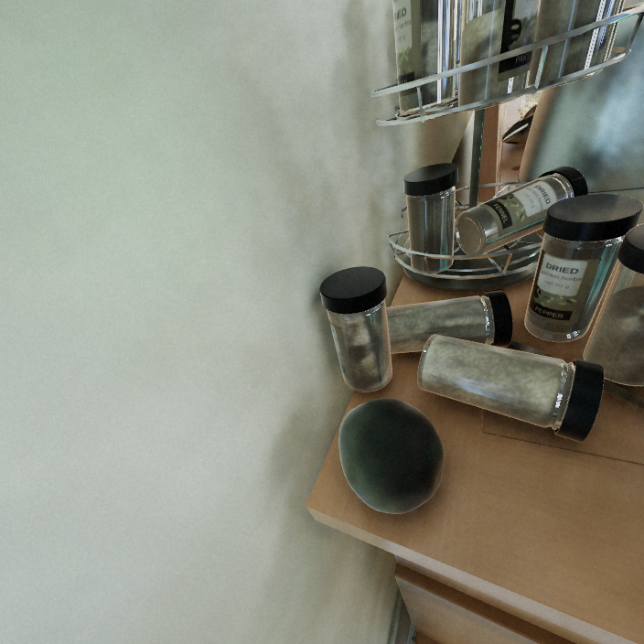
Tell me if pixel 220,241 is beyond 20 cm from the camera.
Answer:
no
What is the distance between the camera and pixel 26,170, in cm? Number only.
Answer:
6.8
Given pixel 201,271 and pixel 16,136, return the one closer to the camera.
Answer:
pixel 16,136
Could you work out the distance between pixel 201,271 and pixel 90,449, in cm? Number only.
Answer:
6.9
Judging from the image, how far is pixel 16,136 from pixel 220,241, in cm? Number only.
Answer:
6.1
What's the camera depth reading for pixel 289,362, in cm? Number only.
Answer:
17.4
